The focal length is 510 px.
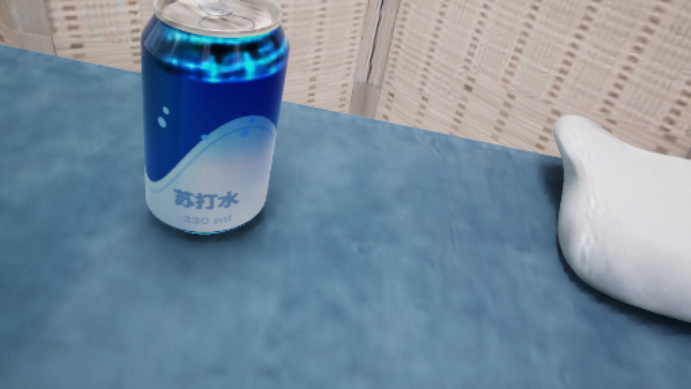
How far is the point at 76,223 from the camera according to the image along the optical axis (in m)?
0.267

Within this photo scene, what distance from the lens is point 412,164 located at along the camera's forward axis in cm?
35.7

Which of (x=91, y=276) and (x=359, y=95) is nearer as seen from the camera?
(x=91, y=276)

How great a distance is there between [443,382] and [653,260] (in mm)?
138

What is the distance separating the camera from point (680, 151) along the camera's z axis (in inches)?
23.55

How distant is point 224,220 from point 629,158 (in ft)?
0.826

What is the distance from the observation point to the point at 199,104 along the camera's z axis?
21.5 cm

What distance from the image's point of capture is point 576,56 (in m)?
0.638

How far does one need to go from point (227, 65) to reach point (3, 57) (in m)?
0.285

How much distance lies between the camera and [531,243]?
308 mm

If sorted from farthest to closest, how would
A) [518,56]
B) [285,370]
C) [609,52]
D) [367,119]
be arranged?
[518,56] > [609,52] > [367,119] > [285,370]

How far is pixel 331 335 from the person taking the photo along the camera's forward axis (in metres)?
0.236

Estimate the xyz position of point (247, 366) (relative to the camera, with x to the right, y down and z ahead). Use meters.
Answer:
(-0.042, 0.073, 0.217)

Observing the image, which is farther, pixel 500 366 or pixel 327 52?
pixel 327 52

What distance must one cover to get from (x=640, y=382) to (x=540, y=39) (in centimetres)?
52.3

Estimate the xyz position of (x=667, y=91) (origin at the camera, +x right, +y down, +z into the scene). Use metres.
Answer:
(0.368, -0.118, 0.585)

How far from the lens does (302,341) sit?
0.758ft

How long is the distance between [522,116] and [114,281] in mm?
615

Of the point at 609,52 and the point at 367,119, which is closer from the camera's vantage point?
the point at 367,119

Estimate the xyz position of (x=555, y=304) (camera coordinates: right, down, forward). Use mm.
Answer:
(112, 58, 272)

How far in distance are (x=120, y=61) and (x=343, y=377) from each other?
0.556 meters

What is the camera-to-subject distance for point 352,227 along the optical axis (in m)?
0.296

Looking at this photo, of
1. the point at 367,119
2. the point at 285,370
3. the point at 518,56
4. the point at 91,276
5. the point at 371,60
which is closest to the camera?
the point at 285,370
